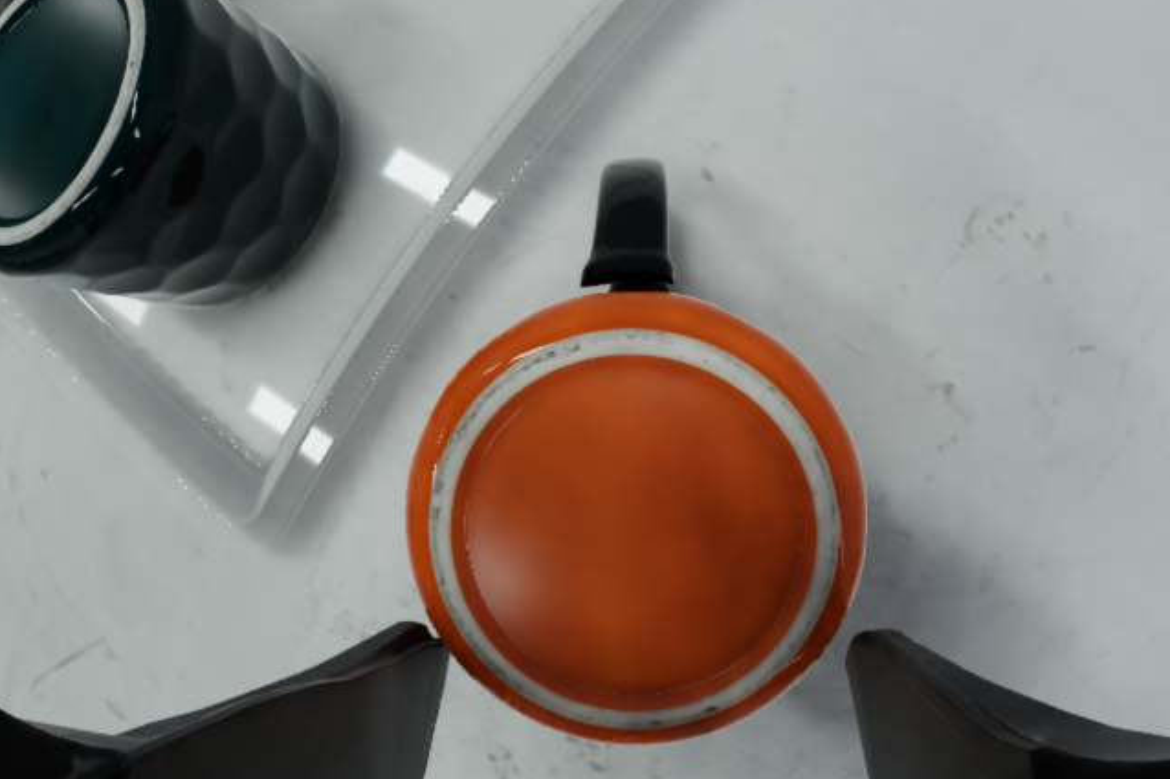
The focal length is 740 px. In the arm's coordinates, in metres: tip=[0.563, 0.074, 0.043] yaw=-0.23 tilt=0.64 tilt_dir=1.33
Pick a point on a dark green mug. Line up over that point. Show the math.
Dark green mug: at (131, 147)
Where the gripper would land: (651, 543)
Error right in the picture ≈ -0.102 m
Error up in the picture ≈ 0.099 m
Picture right, in the arm's axes = (cos(yaw), sin(yaw)) = (cos(-0.23), sin(-0.23)) = (0.974, -0.228)
Picture up, in the arm's axes = (-sin(yaw), cos(yaw)) = (0.228, 0.974)
Move = error right × picture right + error up × picture up = -0.102 × (0.974, -0.228) + 0.099 × (0.228, 0.974) = (-0.077, 0.120) m
New position = tip + move = (0.563, 0.074) + (-0.077, 0.120) = (0.486, 0.194) m
Distance to move = √((-0.077)² + 0.120²) = 0.143 m
Lined up before moving (within 0.02 m)? 0.143 ≥ 0.02, so no
